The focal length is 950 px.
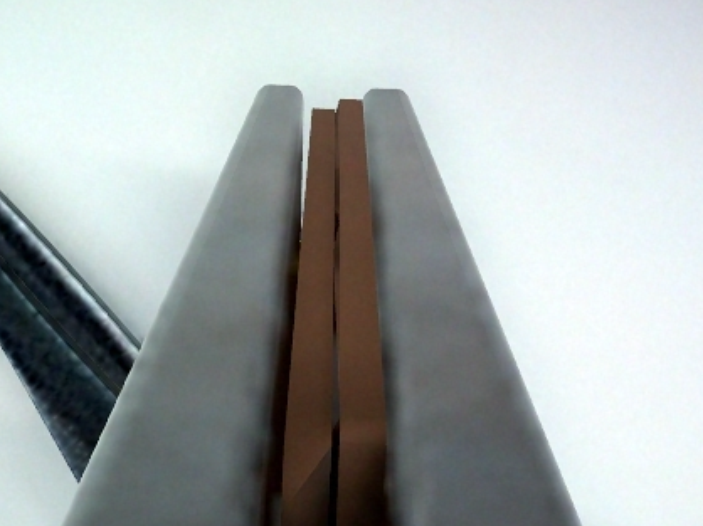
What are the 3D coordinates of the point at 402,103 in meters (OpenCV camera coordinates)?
(0.004, -0.013, 0.078)

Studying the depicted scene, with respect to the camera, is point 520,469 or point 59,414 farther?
point 59,414

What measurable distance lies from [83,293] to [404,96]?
1.74 inches

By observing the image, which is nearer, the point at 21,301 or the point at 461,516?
the point at 461,516

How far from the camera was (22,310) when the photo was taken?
10.0 centimetres

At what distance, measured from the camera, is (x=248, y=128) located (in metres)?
0.071

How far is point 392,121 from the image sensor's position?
7.3 cm

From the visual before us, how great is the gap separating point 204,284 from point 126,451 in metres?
0.014

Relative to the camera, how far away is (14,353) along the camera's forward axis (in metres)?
0.101

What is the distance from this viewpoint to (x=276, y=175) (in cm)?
6.3

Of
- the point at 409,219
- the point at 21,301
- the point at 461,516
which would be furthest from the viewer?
the point at 21,301

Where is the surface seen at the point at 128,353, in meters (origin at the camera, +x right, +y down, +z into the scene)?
(-0.025, 0.010, 0.104)

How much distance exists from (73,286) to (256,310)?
6.1 centimetres

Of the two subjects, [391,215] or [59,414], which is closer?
[391,215]

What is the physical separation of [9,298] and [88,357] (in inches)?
0.41

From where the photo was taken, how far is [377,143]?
0.069 metres

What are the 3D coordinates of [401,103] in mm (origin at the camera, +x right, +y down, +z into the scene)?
(4, -13, 78)

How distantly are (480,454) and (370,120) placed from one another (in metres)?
0.042

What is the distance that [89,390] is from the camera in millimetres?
102

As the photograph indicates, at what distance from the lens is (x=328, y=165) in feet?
0.227

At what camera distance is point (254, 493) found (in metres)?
0.036

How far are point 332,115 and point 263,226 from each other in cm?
2.6

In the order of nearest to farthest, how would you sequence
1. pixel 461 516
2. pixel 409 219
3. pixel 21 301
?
1. pixel 461 516
2. pixel 409 219
3. pixel 21 301
